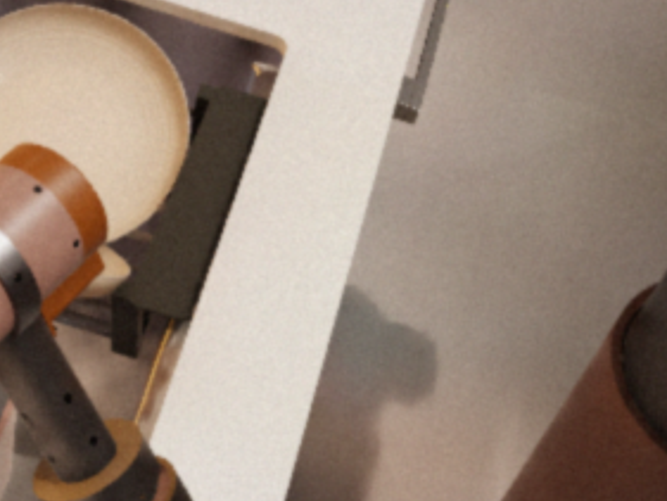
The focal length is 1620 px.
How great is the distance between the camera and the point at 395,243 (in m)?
2.230

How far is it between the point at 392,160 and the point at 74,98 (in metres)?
1.135

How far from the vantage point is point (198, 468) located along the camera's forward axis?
39.51 inches

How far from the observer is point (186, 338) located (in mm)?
1057

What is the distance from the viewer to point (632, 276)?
89.84 inches

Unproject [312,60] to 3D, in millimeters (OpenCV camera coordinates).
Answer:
(-16, -144, 1225)

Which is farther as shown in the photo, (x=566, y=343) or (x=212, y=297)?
(x=566, y=343)

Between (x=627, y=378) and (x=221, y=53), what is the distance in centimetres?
39.3

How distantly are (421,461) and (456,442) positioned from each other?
57mm

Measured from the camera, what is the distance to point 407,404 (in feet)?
6.830

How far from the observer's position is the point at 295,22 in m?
1.244

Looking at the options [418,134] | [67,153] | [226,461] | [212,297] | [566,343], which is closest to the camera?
[226,461]

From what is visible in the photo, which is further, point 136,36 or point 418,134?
point 418,134

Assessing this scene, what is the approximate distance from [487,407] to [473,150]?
0.427 m

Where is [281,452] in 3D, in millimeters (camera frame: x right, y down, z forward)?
(-33, 127, 1023)

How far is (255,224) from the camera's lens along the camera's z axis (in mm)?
1123

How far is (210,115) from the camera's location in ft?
3.929
